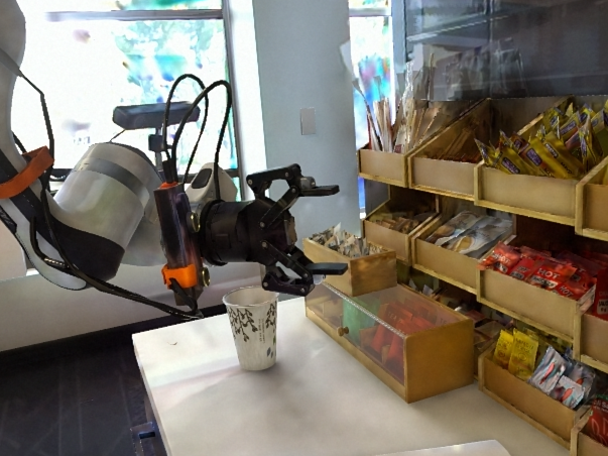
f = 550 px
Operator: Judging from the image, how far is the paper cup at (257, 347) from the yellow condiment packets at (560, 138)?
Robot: Roughly 20.2 in.
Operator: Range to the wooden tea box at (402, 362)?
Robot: Roughly 29.0 in.
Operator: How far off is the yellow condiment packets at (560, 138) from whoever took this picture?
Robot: Roughly 22.9 in.
